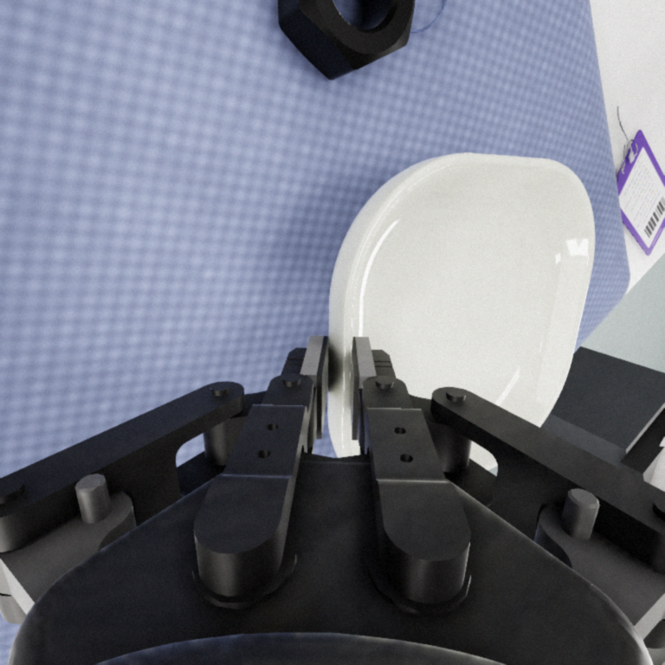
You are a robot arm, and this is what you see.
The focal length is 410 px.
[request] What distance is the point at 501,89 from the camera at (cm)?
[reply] 20.6 cm
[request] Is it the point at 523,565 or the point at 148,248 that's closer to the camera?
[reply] the point at 523,565
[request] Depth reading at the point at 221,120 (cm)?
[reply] 14.7 cm
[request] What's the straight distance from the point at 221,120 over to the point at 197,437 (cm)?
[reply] 12.6 cm
